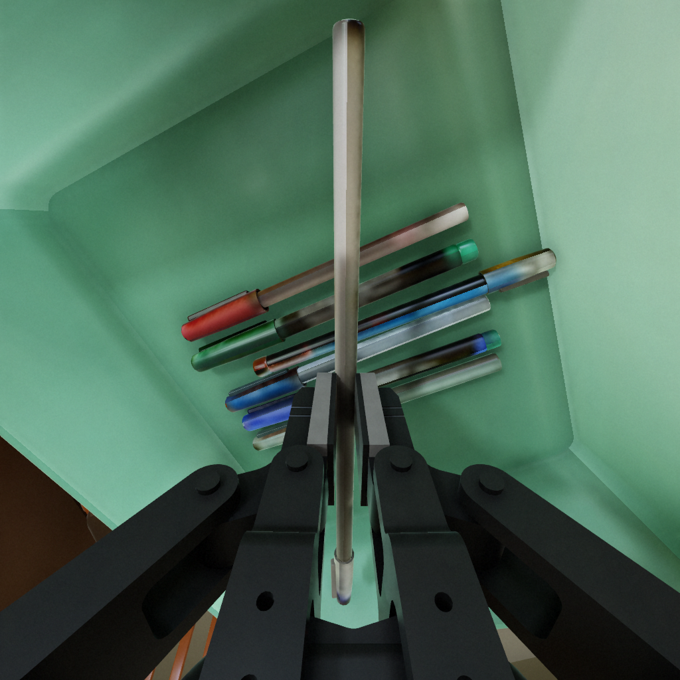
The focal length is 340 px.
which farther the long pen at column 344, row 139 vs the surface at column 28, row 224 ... The surface at column 28, row 224
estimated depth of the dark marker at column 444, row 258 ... 14.5 cm
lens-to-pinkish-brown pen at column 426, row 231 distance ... 14.0 cm
